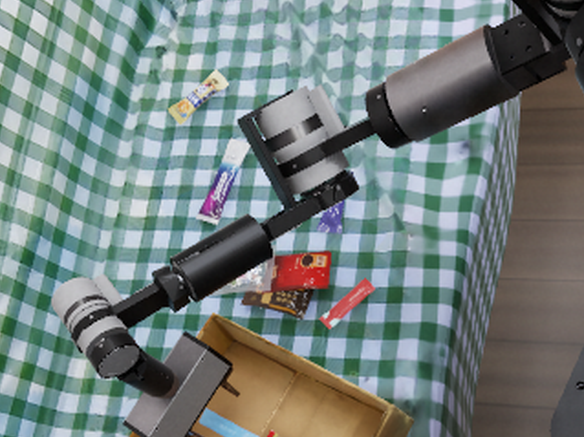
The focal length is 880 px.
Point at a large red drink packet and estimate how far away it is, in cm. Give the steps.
Pixel: (304, 264)
Edge pixels: (272, 274), (329, 269)
Apparent span = √((329 − 272)² + (274 − 269)²) = 57 px
Physical span ≈ 9.1 cm
Distance = focal length × physical span ÷ apparent span = 880 × 9.1 ÷ 57 = 140.5 cm
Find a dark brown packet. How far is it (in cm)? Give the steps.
Pixel: (299, 308)
Edge pixels: (251, 290), (309, 304)
Apparent span = √((309 − 251)² + (304 − 290)²) = 60 px
Physical span ≈ 9.8 cm
Distance = focal length × physical span ÷ apparent span = 880 × 9.8 ÷ 60 = 143.7 cm
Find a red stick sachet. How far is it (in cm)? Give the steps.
Pixel: (337, 309)
Edge pixels: (324, 323), (370, 283)
Apparent span = √((370 − 324)² + (323 − 283)²) = 61 px
Physical span ≈ 9.4 cm
Distance = focal length × physical span ÷ apparent span = 880 × 9.4 ÷ 61 = 135.6 cm
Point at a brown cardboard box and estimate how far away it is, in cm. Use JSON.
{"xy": [334, 434], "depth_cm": 126.5}
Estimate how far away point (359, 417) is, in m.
1.262
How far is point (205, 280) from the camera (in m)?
1.032
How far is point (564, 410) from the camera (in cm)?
127.8
